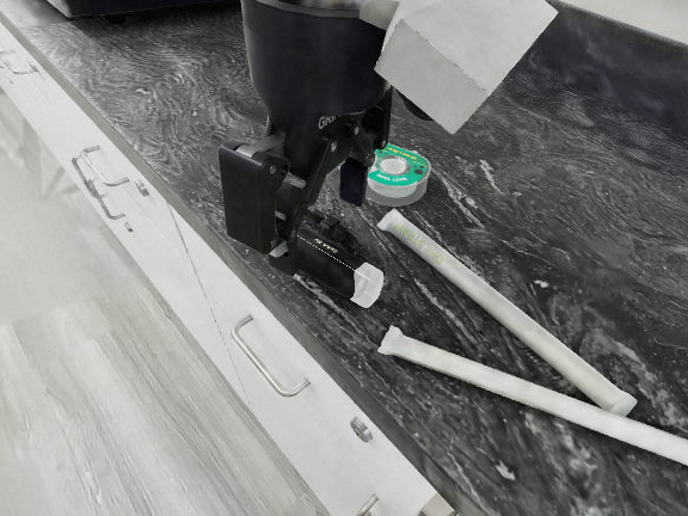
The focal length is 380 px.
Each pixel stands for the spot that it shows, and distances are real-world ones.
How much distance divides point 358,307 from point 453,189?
18.5 centimetres

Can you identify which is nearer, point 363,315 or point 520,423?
point 520,423

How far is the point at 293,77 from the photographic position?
18.4cm

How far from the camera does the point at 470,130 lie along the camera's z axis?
1.584 ft

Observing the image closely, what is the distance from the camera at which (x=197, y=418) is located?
1.090m

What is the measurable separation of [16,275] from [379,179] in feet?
4.970

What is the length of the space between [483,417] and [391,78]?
0.213 m

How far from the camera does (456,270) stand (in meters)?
0.306

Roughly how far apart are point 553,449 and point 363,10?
0.872ft

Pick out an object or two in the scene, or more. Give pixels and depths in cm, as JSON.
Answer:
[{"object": "cabinet door", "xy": [170, 256], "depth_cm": 67.7}, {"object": "white wrapped straw", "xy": [624, 428], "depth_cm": 22.6}]

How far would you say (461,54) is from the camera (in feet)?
0.407

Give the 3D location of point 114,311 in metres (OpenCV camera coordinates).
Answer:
(-0.717, 0.169, 1.313)

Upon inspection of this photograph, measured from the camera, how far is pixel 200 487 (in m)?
0.981

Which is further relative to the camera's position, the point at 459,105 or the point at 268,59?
the point at 268,59

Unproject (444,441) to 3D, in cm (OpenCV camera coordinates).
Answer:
(6.4, 11.4, 23.3)

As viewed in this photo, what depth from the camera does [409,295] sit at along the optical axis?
0.307 meters

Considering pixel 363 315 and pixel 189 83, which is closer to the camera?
pixel 363 315

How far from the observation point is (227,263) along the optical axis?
367mm
